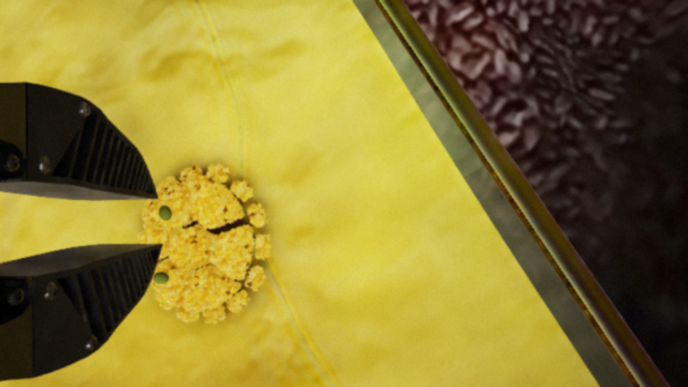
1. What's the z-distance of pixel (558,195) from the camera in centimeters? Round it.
25 cm
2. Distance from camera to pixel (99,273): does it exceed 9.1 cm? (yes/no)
Yes
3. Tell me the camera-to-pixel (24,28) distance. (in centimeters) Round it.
25 cm
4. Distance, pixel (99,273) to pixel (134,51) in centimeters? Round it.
11 cm
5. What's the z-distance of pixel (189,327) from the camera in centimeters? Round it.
22 cm
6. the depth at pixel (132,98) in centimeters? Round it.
23 cm
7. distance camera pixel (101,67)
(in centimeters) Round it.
23 cm
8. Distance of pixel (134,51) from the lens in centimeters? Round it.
22 cm
